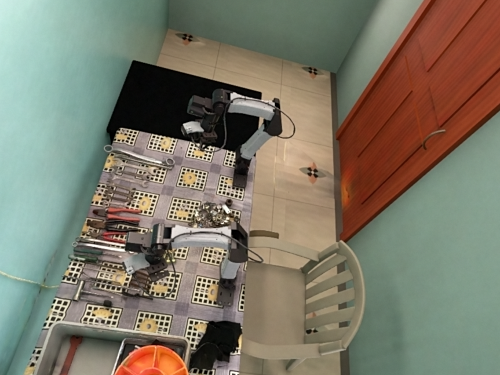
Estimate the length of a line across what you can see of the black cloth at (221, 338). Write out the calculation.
Real size ≈ 21.1 cm
Edge pixels: (204, 369), (231, 321)
Size in the image = √((231 − 204)² + (369 − 321)²) = 55 px
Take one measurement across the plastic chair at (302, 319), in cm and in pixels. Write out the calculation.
Real size ≈ 56.6 cm
Edge pixels: (299, 363), (309, 248)
Size in the image = √((309 − 299)² + (363 − 248)²) = 115 px
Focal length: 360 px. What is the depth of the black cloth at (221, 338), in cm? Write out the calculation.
Distance from the camera = focal length × real size ÷ size in the image = 360 × 21.1 ÷ 55 = 138.1 cm
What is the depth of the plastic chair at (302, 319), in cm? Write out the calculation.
Distance from the camera = focal length × real size ÷ size in the image = 360 × 56.6 ÷ 115 = 177.2 cm
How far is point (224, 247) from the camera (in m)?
1.102
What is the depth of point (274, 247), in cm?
172.3
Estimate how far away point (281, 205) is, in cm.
257.9
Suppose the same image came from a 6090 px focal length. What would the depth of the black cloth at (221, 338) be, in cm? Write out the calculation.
Distance from the camera = focal length × real size ÷ size in the image = 6090 × 21.1 ÷ 55 = 2336.3 cm
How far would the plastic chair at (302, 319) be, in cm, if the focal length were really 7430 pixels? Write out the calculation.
Distance from the camera = focal length × real size ÷ size in the image = 7430 × 56.6 ÷ 115 = 3656.9 cm
